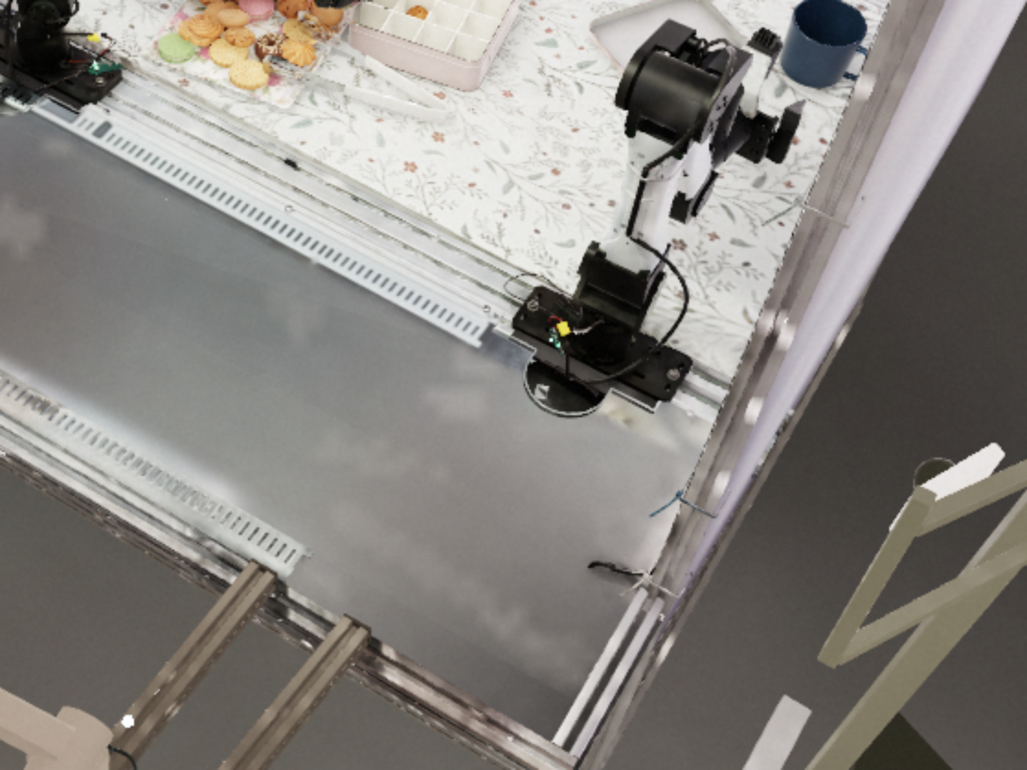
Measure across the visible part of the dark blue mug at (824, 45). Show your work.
Real span ~ 12.2 cm
Edges: (811, 88), (840, 0)
Apparent span = sqrt((840 - 811)**2 + (88 - 0)**2) = 93 px
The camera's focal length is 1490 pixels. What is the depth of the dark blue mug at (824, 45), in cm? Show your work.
Distance from the camera = focal length * real span / apparent span = 1490 * 12.2 / 93 = 195.5 cm
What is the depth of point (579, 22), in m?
2.021
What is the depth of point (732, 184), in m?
1.865
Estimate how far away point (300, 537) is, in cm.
152.1
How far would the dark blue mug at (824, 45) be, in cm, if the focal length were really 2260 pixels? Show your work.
Distance from the camera = focal length * real span / apparent span = 2260 * 12.2 / 93 = 296.5 cm
